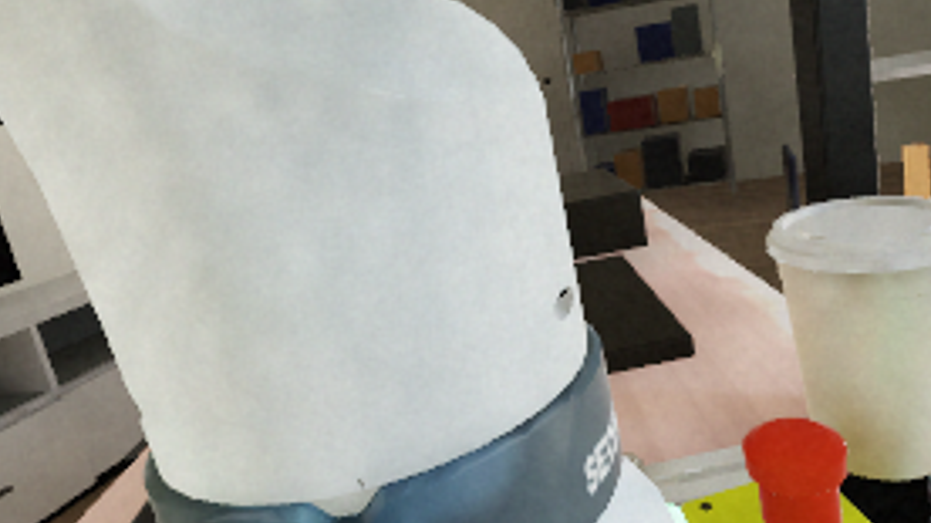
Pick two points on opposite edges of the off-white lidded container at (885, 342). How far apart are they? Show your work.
Physical span: about 13.7 cm
Edges: (873, 196), (873, 479)
Span in pixels = 479 - 196 = 283 px
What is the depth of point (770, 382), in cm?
50.2
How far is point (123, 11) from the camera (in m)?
0.105
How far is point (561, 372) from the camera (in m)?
0.152
